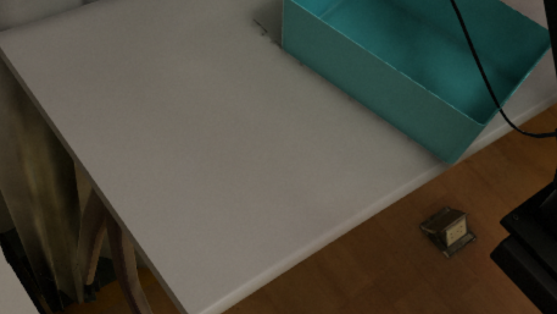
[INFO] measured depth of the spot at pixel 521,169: 192.4 centimetres
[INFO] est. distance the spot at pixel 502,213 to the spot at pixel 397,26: 92.8 centimetres
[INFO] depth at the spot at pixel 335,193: 86.9 centimetres
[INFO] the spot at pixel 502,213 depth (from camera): 181.7 centimetres
